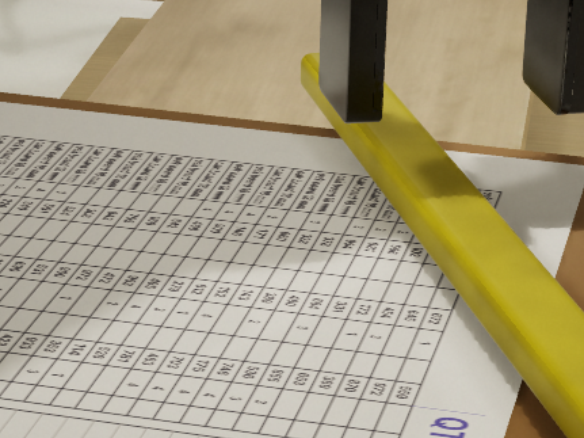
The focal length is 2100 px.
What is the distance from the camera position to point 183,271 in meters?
0.395

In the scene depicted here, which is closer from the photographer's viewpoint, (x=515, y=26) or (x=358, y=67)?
(x=358, y=67)

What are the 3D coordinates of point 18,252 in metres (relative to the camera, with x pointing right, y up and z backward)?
(-0.052, -0.006, -0.401)

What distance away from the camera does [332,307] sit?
382 millimetres

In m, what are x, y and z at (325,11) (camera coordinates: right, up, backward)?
(0.006, 0.039, -0.393)

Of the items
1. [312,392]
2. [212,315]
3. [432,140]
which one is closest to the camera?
[312,392]

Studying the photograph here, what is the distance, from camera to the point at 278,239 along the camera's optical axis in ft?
1.343

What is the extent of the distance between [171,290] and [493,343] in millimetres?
61

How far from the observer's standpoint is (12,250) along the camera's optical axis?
40.2 centimetres

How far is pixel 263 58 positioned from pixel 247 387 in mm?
513

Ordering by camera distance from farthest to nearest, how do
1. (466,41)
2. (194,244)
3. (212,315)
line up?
(466,41) → (194,244) → (212,315)

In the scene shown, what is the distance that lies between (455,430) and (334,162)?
118 mm

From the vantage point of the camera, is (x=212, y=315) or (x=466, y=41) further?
(x=466, y=41)

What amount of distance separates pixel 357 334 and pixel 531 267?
34 millimetres

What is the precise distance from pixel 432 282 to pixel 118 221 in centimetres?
6.6

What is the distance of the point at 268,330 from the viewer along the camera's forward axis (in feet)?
1.223

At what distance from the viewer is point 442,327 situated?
0.375m

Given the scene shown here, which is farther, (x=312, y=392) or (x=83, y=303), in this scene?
(x=83, y=303)

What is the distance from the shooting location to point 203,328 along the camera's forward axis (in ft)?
1.223

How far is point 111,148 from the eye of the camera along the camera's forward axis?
0.452m

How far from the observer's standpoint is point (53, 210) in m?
0.420

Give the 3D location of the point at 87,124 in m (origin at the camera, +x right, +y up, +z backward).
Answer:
(-0.045, 0.021, -0.465)

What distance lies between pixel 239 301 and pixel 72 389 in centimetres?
4.4
